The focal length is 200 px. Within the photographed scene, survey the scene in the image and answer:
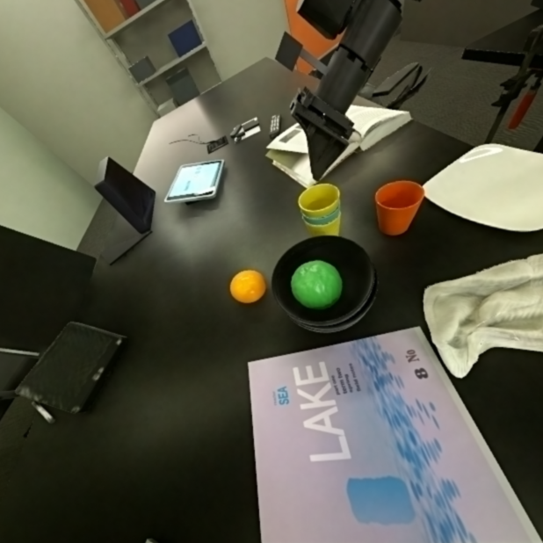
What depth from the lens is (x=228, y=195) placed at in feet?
2.46

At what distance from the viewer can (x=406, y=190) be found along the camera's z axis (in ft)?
1.31

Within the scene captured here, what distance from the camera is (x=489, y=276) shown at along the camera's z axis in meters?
0.29

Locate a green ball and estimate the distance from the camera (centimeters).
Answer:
(320, 290), 30.2 centimeters

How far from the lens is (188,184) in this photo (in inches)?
31.07

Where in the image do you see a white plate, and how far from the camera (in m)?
[523, 184], 0.390 m

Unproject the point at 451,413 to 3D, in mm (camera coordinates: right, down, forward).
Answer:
(229, 181, 262)

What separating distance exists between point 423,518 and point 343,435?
10.0 centimetres

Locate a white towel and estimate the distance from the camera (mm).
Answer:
[513, 313], 264 mm

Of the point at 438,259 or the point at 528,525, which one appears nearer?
the point at 528,525

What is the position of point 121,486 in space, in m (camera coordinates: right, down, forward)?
(-0.256, 0.366, 0.348)

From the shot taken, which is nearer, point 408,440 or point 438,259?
point 408,440

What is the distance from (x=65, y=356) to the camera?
541 millimetres

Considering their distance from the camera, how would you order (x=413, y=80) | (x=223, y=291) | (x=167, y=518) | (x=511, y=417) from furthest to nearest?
(x=413, y=80) → (x=223, y=291) → (x=167, y=518) → (x=511, y=417)

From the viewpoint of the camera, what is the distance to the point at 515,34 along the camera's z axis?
0.48 m

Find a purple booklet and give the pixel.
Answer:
[351, 477]

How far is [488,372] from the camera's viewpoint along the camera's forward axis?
271 millimetres

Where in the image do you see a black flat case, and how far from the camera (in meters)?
[71, 357], 0.532 meters

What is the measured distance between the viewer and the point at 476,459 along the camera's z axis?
0.23m

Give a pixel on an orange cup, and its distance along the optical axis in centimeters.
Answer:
(391, 213), 37.4 centimeters

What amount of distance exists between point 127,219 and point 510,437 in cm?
104.9

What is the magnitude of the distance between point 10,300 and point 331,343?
109.4cm

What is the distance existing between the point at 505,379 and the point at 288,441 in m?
0.30
